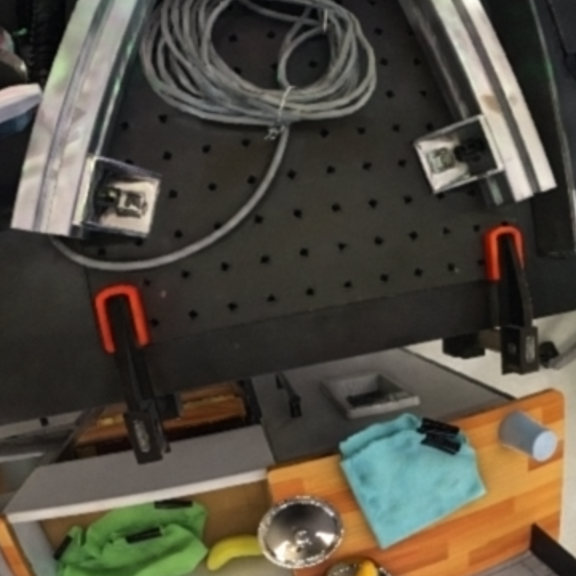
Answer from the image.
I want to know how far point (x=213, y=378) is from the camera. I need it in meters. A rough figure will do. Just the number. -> 0.31
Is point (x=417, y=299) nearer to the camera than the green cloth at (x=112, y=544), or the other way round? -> point (x=417, y=299)
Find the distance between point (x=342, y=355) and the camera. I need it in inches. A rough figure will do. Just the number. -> 12
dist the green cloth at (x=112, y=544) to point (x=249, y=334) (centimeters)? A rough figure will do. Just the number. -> 40
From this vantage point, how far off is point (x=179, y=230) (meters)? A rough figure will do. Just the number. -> 0.29
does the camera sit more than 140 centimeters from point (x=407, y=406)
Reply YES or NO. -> NO
